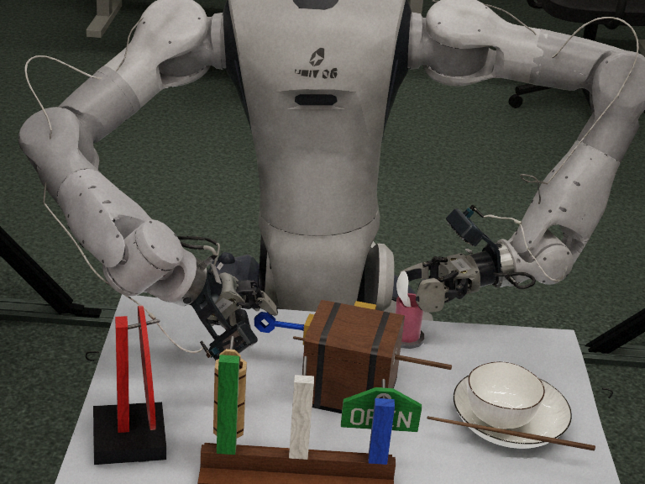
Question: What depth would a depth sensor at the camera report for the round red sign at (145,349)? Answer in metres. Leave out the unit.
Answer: 1.36

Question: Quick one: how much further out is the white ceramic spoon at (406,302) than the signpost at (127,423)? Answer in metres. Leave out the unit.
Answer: 0.24

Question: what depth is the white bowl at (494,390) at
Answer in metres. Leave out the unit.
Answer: 1.61

